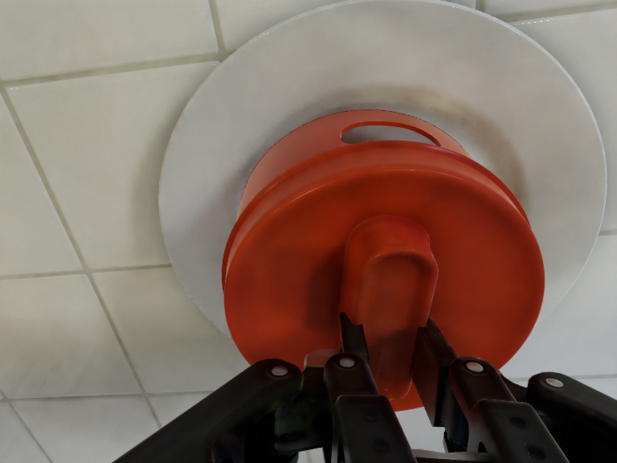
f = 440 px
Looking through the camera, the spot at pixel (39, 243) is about 261mm away.
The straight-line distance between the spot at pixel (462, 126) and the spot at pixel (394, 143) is 72mm.
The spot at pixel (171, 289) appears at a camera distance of 274mm.
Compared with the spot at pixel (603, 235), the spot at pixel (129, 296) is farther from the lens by 41mm.
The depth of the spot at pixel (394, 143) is 146mm.
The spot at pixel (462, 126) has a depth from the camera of 201mm.
